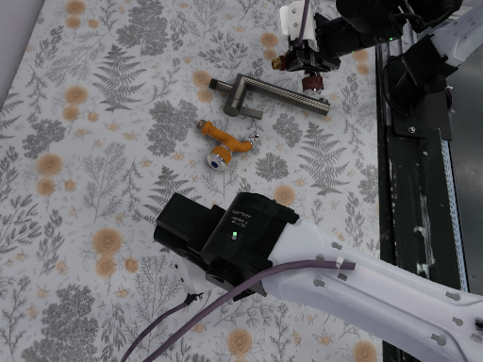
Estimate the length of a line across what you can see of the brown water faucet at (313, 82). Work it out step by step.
True span: about 3.6 cm
Edges: (301, 82), (322, 82)
Span in pixels = 322 - 301 = 21 px
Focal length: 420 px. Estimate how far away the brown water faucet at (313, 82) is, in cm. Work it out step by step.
Depth = focal length * true span / span in pixels = 420 * 3.6 / 21 = 72.0 cm
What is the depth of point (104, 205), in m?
0.716
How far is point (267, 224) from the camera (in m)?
0.358
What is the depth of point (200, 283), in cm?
52.9
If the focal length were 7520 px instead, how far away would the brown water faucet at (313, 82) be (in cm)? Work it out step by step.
Depth = focal length * true span / span in pixels = 7520 * 3.6 / 21 = 1289.1 cm
